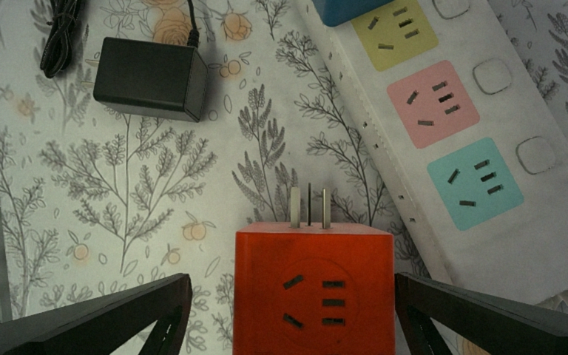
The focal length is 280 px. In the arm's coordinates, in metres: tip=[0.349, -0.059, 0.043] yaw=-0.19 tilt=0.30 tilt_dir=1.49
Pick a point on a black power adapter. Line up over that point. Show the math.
Black power adapter: at (139, 83)
Spot straight below the gripper: (293, 268)
Gap right in the picture: about -0.079 m
Gap up in the picture: about 0.098 m
Picture right, in the arm's axes = (cos(yaw), sin(yaw)) = (cos(-0.19), sin(-0.19)) = (0.982, -0.189)
Picture up, in the arm's axes = (-sin(yaw), cos(yaw)) = (0.189, 0.982)
Move = gap right * picture right + gap up * picture up = -0.079 * (0.982, -0.189) + 0.098 * (0.189, 0.982) = (-0.059, 0.111) m
Goal = tip + move = (0.349, -0.059) + (-0.059, 0.111) = (0.290, 0.052) m
Distance to move = sqrt((-0.059)^2 + 0.111^2) = 0.126 m
Lined up before the move (within 0.02 m)? 0.126 >= 0.02, so no
